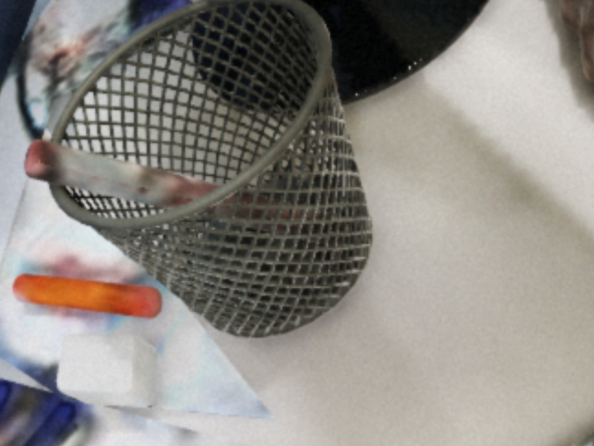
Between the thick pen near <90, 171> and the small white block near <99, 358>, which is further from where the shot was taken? the small white block
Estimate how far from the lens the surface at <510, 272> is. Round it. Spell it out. eleven inches
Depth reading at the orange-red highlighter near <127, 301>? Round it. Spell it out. twelve inches
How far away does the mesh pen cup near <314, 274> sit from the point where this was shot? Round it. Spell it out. ten inches
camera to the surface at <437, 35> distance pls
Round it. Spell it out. thirteen inches
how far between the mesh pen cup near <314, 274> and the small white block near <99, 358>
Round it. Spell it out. four inches
